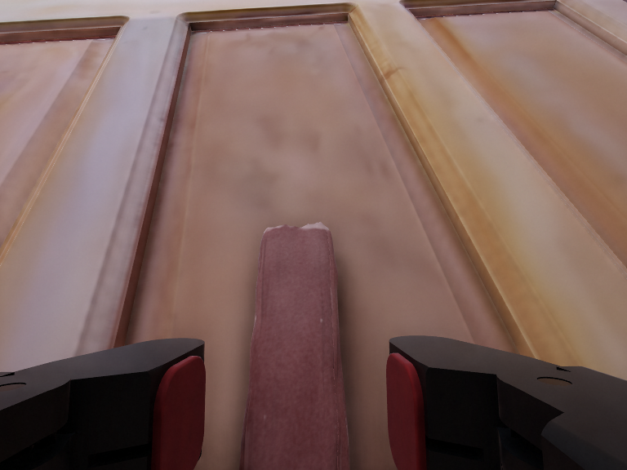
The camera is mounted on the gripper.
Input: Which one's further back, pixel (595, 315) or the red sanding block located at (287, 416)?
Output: pixel (595, 315)
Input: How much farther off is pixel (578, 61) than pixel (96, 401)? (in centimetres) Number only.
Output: 25.6
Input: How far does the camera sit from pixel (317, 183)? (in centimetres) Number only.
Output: 23.2
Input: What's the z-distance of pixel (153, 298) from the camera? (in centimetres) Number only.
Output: 18.4
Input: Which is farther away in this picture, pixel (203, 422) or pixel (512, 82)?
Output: pixel (512, 82)
